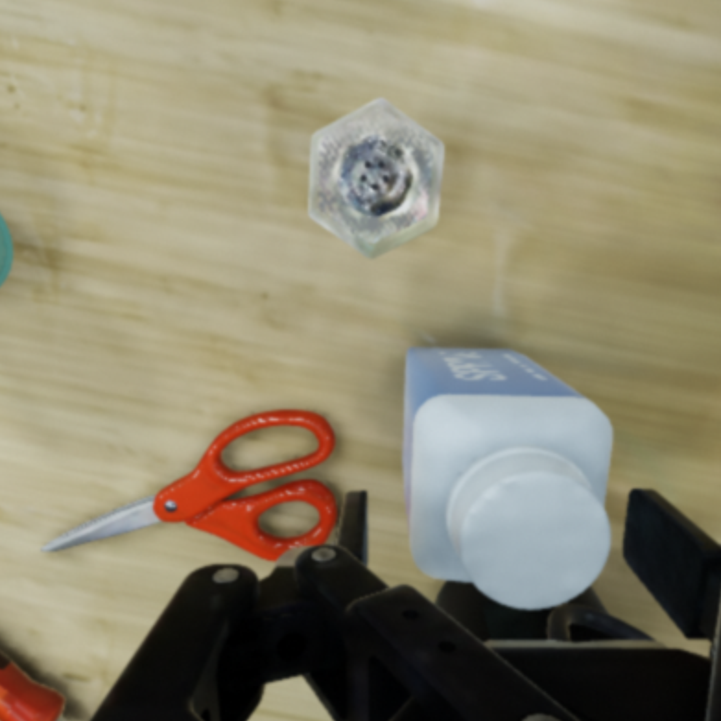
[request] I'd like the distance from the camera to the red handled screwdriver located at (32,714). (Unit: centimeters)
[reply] 28 cm
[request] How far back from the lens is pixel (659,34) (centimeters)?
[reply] 25 cm
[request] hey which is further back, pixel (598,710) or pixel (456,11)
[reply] pixel (456,11)
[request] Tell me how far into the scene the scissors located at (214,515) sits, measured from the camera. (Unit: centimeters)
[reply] 28 cm
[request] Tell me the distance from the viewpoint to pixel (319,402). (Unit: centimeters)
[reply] 28 cm
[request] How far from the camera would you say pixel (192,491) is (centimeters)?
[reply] 28 cm
